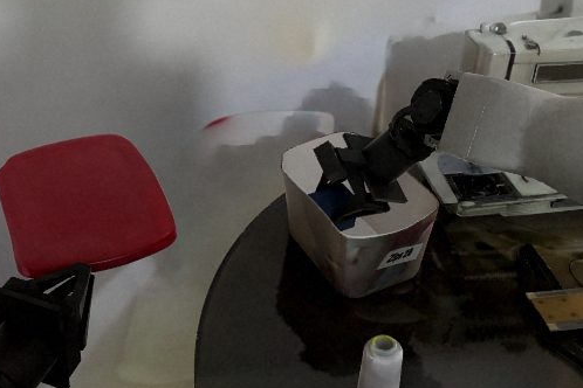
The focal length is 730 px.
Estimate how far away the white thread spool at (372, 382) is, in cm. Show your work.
Physical size ≈ 4.1 cm
Opposite edges: (358, 381), (399, 385)
Size in pixels = √((399 − 358)² + (385 − 381)²) = 41 px
Distance from the camera = focal length × physical size ÷ size in pixels = 730 × 4.1 ÷ 41 = 73.0 cm
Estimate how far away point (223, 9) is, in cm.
109.3
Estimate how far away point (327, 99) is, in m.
1.203
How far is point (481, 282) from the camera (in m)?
0.969
